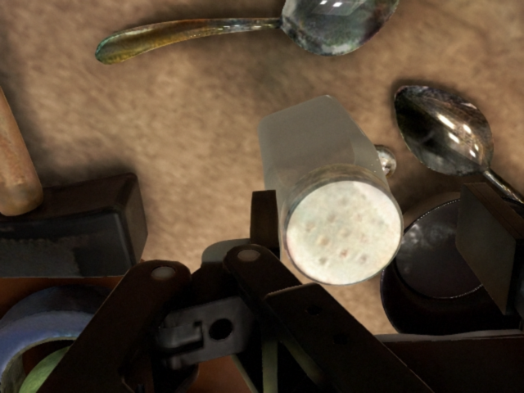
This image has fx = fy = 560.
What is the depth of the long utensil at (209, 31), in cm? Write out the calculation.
Actual span ≈ 12.6 cm
Edges: (109, 35), (383, 25)
Span in the image = √((383 - 109)² + (35 - 25)²) = 274 px
Distance from the camera = focal length · actual span / span in the image = 560 · 12.6 / 274 = 25.8 cm
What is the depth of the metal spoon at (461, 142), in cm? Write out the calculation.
Actual span ≈ 3.6 cm
Edges: (449, 175), (475, 105)
Span in the image = √((475 - 449)² + (175 - 105)²) = 75 px
Distance from the camera = focal length · actual span / span in the image = 560 · 3.6 / 75 = 26.9 cm
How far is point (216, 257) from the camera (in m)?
0.135
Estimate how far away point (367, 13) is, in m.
0.257
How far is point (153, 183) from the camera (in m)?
0.291
